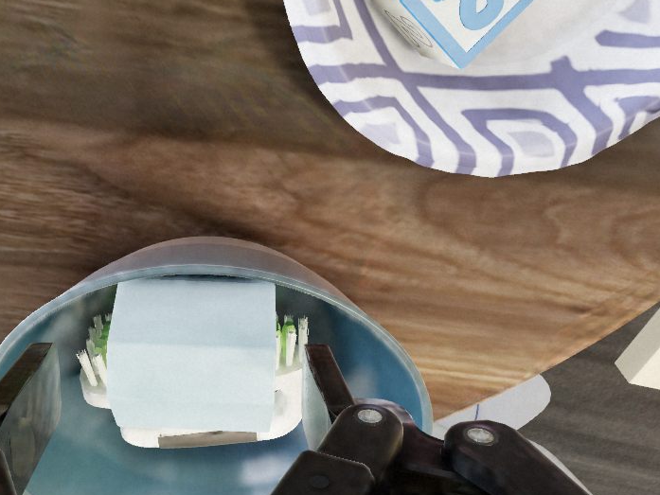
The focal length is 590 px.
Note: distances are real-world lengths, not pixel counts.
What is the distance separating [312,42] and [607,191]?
6.01 inches

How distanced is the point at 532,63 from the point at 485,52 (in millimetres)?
16

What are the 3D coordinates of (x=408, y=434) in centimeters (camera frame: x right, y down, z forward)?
(1.4, 3.7, 12.3)

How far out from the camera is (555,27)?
0.733 ft

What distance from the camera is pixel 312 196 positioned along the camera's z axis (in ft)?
0.823

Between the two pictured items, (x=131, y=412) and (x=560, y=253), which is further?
(x=560, y=253)

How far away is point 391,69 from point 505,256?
4.43 inches

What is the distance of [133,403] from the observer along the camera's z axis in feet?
0.570

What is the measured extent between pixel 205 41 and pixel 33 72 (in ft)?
0.217

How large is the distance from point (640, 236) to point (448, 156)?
124 mm

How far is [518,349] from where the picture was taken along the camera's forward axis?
0.315m

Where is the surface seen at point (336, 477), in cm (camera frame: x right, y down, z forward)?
(0.0, 3.3, 8.9)

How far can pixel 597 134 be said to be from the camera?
0.207 metres

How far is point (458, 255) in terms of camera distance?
27.8 cm

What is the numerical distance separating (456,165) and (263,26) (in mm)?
83

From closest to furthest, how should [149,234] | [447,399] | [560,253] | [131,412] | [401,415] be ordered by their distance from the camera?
[401,415]
[131,412]
[149,234]
[560,253]
[447,399]

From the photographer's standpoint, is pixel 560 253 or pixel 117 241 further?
pixel 560 253

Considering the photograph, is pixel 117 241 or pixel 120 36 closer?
pixel 120 36

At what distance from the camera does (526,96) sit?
220mm

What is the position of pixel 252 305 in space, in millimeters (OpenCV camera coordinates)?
(-25, 18, 183)

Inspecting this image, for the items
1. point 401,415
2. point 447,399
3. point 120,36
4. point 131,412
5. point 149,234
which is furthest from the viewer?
point 447,399

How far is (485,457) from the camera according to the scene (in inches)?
4.23

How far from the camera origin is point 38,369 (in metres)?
0.132
